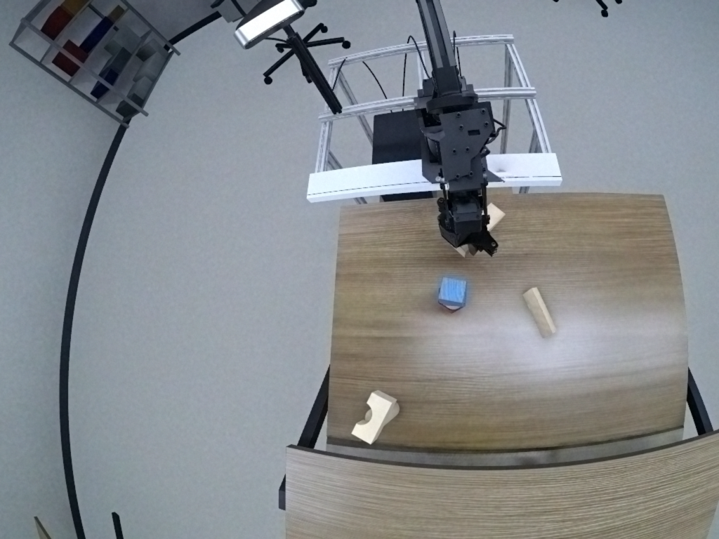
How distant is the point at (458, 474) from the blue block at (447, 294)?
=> 8.4 inches
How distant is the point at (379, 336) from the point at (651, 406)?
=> 19.0 inches
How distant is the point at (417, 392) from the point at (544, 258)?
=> 11.5 inches
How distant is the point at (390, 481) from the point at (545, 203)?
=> 18.9 inches
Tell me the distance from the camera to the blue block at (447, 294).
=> 14.3 inches
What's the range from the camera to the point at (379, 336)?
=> 20.0 inches
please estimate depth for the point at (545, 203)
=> 18.5 inches
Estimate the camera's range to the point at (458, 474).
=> 11.8 inches
